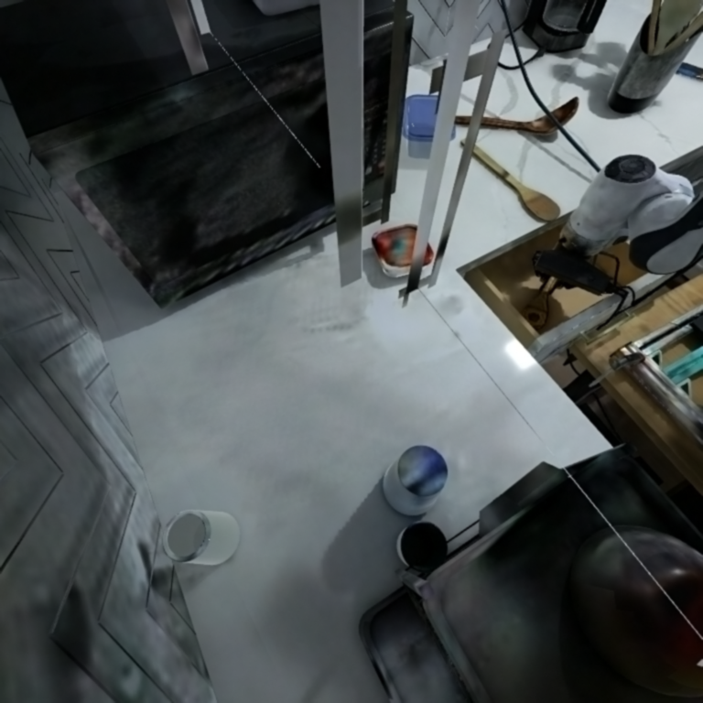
Input: i need the depth for the whitish-grey cylinder at pixel [207, 542]
Answer in cm. Format: JSON
Output: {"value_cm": 45.3}
Input: Compute the depth of the cylindrical container at pixel [403, 490] in camera coordinates. Answer in cm. Format: JSON
Output: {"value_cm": 46.4}
Input: Given the dark blue cord at pixel [513, 38] and pixel [139, 243], return the one farther from the camera. Format: JSON
Output: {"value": "dark blue cord at pixel [513, 38]"}
Input: Tell me: pixel [262, 32] or the grey utensil holder at pixel [642, 76], which is nearer the camera? Format: JSON
Output: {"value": "pixel [262, 32]"}
Input: Where along the depth axis is pixel [122, 143], counting from the camera (cm)? Format: JSON
Output: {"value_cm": 46.4}
